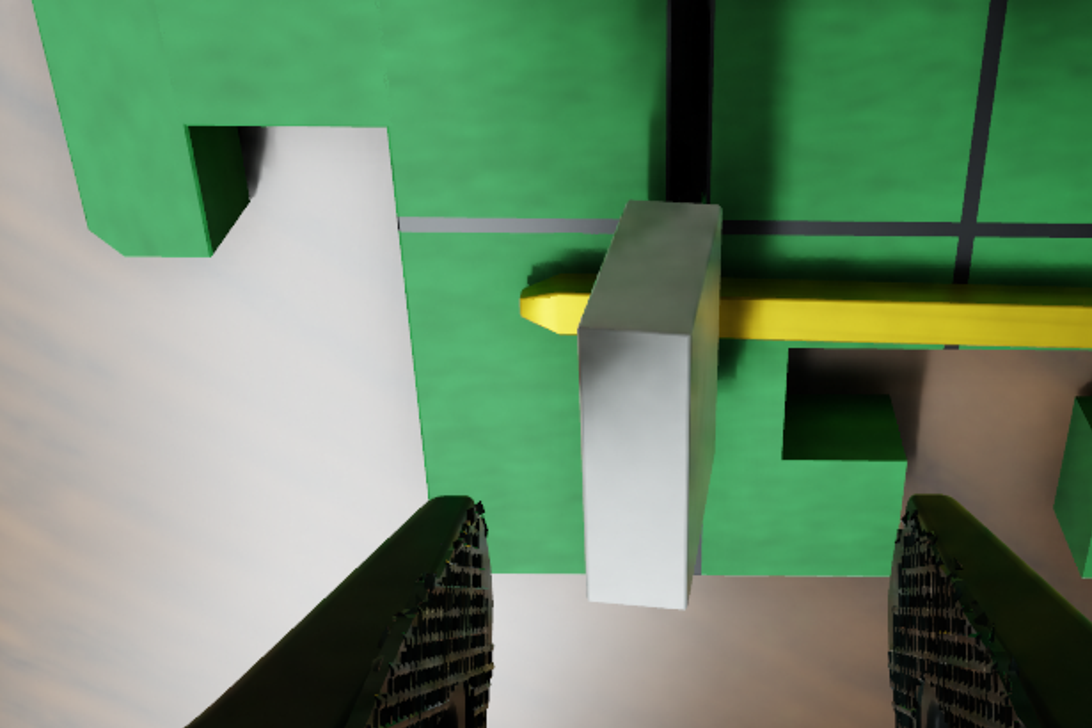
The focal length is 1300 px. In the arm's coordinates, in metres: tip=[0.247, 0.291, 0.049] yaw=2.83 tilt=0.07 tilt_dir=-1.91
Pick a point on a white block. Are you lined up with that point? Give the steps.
White block: pixel (647, 503)
Going straight down, the gripper lands at: (690, 464)
Gap right in the picture: about -0.003 m
Gap up in the picture: about -0.003 m
Picture right, in the arm's axes = (cos(yaw), sin(yaw)) = (cos(2.83), sin(2.83)) = (-0.952, 0.307)
Picture up, in the arm's axes = (-sin(yaw), cos(yaw)) = (-0.307, -0.952)
Move = gap right * picture right + gap up * picture up = -0.003 * (-0.952, 0.307) + (-0.003) * (-0.307, -0.952) = (0.004, 0.002) m
Target = tip + move = (0.247, 0.291) + (0.004, 0.002) = (0.251, 0.293) m
Distance to move = sqrt(0.004^2 + 0.002^2) = 0.004 m
Lined up (within 0.02 m)? 0.004 < 0.02, so yes
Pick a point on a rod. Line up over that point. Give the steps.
Rod: pixel (959, 325)
Going straight down, the gripper lands at: (690, 464)
Gap right in the picture: about 0.028 m
Gap up in the picture: about -0.002 m
Picture right, in the arm's axes = (cos(yaw), sin(yaw)) = (cos(2.83), sin(2.83)) = (-0.952, 0.307)
Picture up, in the arm's axes = (-sin(yaw), cos(yaw)) = (-0.307, -0.952)
Move = gap right * picture right + gap up * picture up = 0.028 * (-0.952, 0.307) + (-0.002) * (-0.307, -0.952) = (-0.026, 0.010) m
Target = tip + move = (0.247, 0.291) + (-0.026, 0.010) = (0.221, 0.301) m
Distance to move = sqrt((-0.026)^2 + 0.010^2) = 0.028 m
Lined up to begin with (within 0.02 m)? 0.028 >= 0.02, so no
